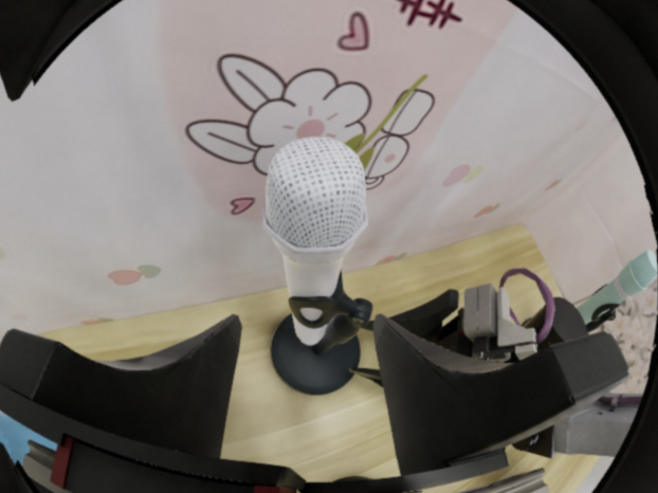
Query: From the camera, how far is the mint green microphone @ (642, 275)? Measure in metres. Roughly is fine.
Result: Roughly 0.22m from the viewpoint.
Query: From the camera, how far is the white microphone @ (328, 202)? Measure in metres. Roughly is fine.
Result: Roughly 0.11m from the viewpoint.
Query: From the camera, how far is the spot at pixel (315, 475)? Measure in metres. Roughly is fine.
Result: Roughly 0.28m from the viewpoint.
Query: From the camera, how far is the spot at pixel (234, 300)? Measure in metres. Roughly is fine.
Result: Roughly 0.37m from the viewpoint.
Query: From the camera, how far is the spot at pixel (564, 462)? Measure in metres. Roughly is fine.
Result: Roughly 0.33m from the viewpoint.
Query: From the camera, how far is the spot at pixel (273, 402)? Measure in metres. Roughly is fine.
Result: Roughly 0.32m from the viewpoint.
